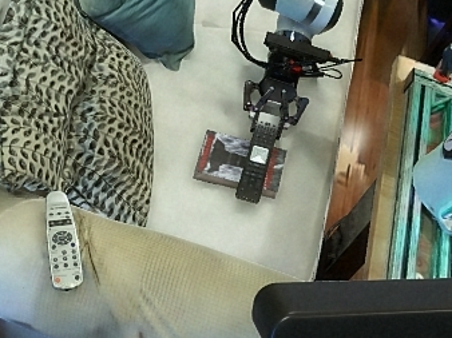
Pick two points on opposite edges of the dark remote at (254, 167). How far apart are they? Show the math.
Physical size: about 19.1 cm
Edges: (246, 201), (269, 113)
Apparent size = sqrt((269 - 246)^2 + (201 - 113)^2) = 91 px
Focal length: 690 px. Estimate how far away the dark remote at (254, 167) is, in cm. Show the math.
Distance = focal length * physical size / apparent size = 690 * 19.1 / 91 = 144.8 cm
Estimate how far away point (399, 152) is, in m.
1.230
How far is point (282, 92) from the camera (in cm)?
143.0
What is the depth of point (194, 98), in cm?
151.4
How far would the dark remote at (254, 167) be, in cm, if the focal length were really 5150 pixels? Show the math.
Distance = focal length * physical size / apparent size = 5150 * 19.1 / 91 = 1080.9 cm
